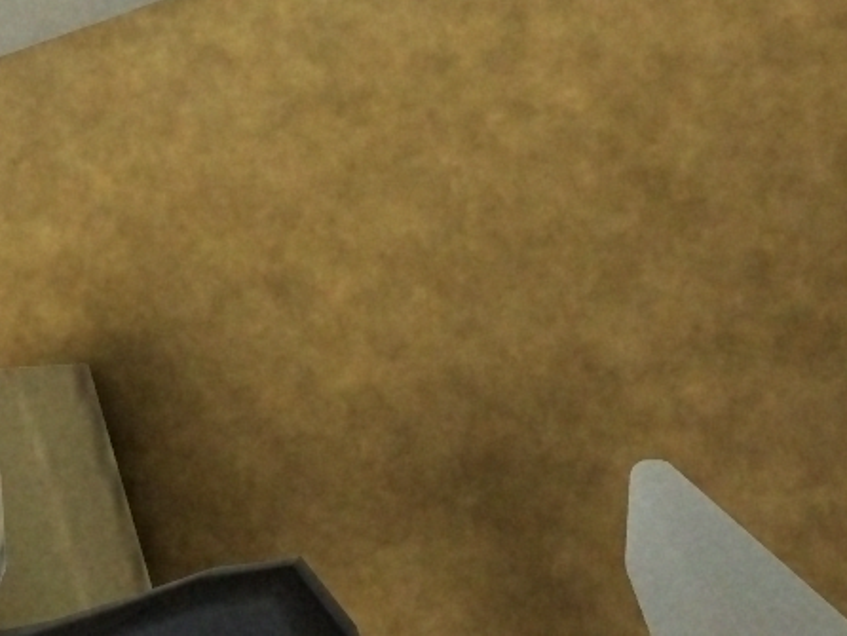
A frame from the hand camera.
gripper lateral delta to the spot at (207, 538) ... 3.5 centimetres left
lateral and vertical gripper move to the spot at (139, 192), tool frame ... 5.6 centimetres left and 1.4 centimetres down
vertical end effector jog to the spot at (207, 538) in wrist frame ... 10.9 centimetres down
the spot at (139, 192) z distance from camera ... 42.9 centimetres
